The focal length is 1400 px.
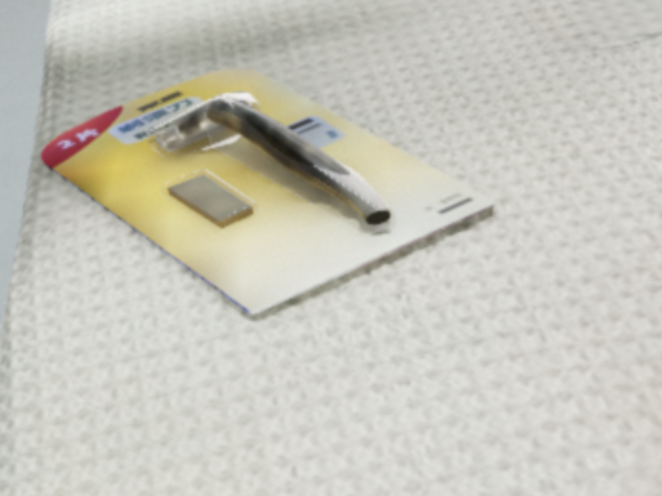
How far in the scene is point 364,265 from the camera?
43.6 centimetres

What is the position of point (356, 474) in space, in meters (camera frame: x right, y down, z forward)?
(0.007, 0.057, 0.353)

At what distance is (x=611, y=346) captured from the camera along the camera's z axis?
1.251 feet

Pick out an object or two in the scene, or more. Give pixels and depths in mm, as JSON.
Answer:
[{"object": "yellow razor package", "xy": [253, 234], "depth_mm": 463}]

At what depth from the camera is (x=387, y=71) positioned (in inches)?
22.29

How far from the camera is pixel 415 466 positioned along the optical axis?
1.153ft

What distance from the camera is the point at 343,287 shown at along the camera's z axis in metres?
0.431

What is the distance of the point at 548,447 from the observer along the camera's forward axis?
0.349m

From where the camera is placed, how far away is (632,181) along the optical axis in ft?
1.493

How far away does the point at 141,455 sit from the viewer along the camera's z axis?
37.5 centimetres

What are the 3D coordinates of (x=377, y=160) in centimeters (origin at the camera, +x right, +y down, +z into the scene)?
(1.6, -3.0, 49.3)

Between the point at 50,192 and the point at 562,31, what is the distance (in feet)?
0.686
